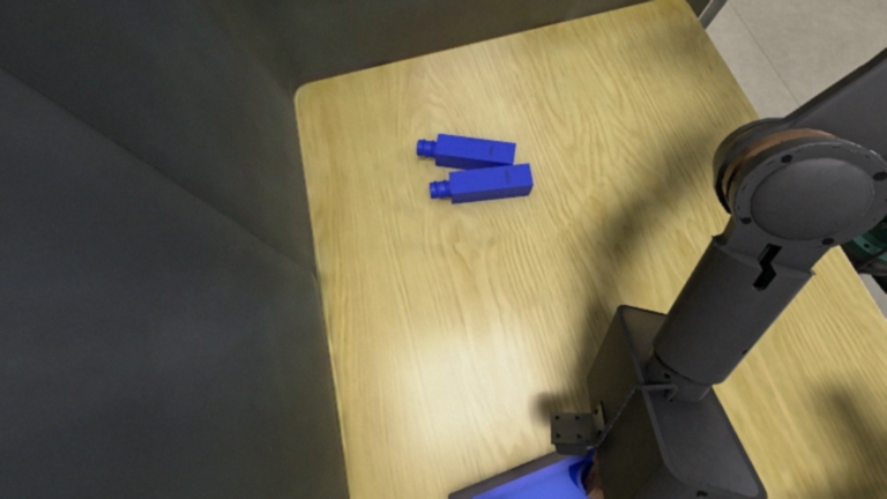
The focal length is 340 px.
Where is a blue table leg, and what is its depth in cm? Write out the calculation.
Location: (520, 185)
Edge pixels: (429, 190), (532, 179)
Apparent size = sqrt((532 - 429)^2 + (190 - 179)^2) = 104 px
True size: about 12.3 cm
Depth = focal length * true size / apparent size = 340 * 12.3 / 104 = 40.2 cm
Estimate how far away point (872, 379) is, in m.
0.349
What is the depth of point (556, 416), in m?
0.284
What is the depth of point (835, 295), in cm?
37.5
